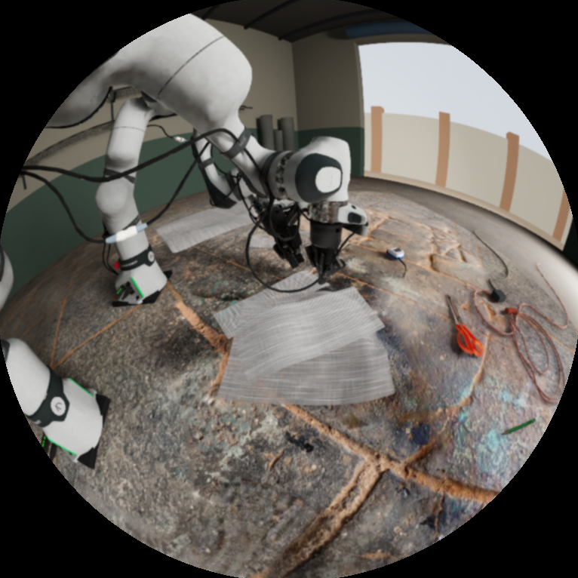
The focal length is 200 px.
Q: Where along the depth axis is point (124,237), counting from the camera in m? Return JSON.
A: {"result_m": 0.214}
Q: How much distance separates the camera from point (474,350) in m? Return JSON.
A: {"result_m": 0.308}
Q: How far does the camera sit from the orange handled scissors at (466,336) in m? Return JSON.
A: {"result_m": 0.334}
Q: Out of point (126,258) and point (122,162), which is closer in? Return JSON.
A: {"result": "point (122,162)"}
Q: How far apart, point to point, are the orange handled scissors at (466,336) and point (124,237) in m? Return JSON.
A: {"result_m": 0.686}
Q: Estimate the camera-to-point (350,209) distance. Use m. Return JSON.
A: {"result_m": 0.382}
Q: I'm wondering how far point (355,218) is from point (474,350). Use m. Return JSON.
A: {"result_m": 0.412}
